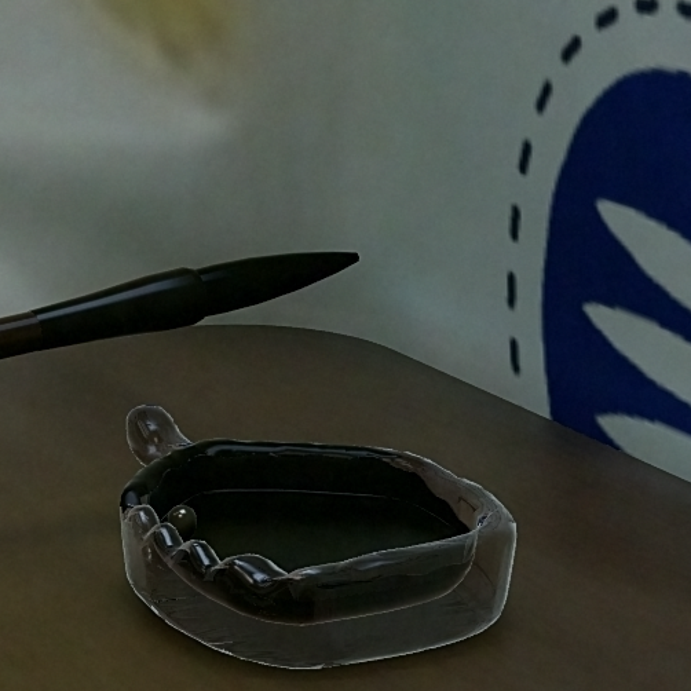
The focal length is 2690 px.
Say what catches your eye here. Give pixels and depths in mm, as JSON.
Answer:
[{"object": "brush", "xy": [81, 318], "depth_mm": 515}, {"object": "dish", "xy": [299, 558], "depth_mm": 487}]

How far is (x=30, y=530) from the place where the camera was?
533 mm

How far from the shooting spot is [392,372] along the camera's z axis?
654mm

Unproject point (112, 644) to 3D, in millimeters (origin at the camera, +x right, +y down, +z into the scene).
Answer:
(-41, 53, 475)

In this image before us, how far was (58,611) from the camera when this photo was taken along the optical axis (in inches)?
19.29

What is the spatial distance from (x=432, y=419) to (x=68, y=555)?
124 millimetres

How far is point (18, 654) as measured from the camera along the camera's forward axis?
46.9 cm

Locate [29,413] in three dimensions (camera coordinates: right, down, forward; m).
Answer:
(-0.072, 0.016, 0.612)

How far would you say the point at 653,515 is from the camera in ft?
1.814

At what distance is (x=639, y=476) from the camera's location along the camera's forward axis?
0.578m

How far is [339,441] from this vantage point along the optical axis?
59.8cm

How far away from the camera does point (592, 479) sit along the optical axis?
575 millimetres

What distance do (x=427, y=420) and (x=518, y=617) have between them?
12.7cm

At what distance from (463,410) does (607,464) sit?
4.9cm
